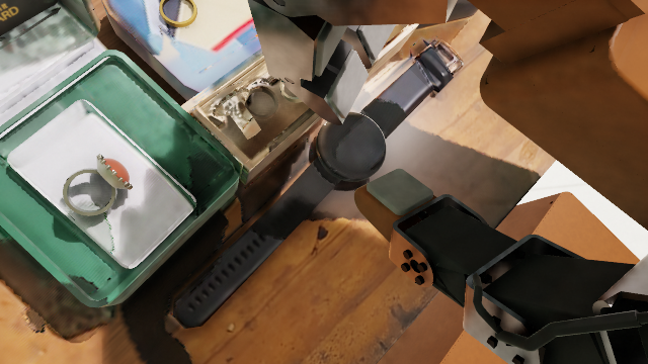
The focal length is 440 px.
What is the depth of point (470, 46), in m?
0.334
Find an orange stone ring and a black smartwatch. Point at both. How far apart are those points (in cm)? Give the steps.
Orange stone ring: pixel (107, 172), depth ≈ 19.1 cm
Black smartwatch: pixel (359, 135), depth ≈ 28.0 cm
Gap across the image ≈ 12.0 cm
Depth gap = 28.0 - 19.1 = 8.9 cm
Straight-line distance = sqrt(gap across the image^2 + depth gap^2) = sqrt(12.0^2 + 8.9^2) = 14.9 cm
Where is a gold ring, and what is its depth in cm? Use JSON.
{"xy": [190, 19], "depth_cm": 25.8}
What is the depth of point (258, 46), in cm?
26.8
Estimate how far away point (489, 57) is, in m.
0.336
